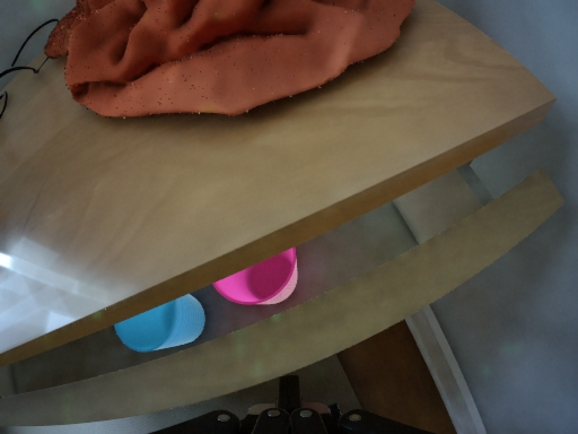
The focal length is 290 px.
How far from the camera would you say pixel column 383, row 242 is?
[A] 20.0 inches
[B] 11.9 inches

B

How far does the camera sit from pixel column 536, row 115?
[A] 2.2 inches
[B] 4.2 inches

B

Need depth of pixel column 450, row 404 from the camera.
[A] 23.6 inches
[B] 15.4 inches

A

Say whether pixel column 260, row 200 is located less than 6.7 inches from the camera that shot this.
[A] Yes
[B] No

A

